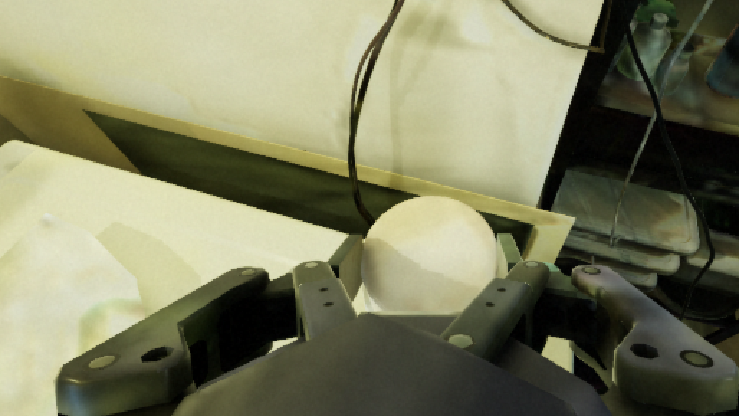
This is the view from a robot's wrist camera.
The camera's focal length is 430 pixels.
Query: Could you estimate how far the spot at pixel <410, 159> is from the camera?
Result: The distance from the camera to the spot at pixel <410, 159> is 49 centimetres.
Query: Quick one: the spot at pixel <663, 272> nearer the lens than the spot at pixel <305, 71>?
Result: No
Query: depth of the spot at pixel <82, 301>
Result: The spot at pixel <82, 301> has a depth from the camera of 44 centimetres.
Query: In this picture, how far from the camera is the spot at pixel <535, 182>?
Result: The photo places the spot at pixel <535, 182> at a depth of 43 centimetres.
